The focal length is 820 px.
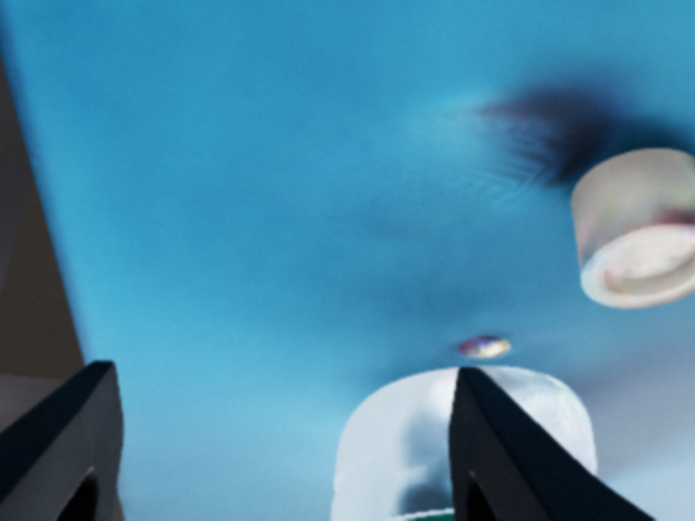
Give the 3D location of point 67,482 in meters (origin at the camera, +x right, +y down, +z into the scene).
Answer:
(-0.031, 0.025, 0.092)

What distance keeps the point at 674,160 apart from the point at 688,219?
1.1 centimetres

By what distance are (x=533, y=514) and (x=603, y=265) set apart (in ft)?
0.186

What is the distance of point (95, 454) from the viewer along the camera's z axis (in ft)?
0.335

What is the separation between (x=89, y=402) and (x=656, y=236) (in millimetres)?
82

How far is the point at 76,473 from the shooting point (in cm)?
9.5

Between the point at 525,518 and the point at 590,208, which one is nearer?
the point at 525,518

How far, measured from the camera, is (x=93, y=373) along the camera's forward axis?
10.5cm

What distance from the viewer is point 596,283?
130mm

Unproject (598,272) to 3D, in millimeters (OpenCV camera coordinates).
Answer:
(39, 2, 128)

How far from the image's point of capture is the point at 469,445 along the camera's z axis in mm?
105

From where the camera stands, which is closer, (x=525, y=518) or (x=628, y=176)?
(x=525, y=518)

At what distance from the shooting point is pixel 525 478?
3.23 inches

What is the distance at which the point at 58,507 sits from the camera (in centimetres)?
8.9

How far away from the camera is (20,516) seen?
0.258ft

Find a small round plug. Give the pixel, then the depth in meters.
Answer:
(628, 263), 0.132 meters
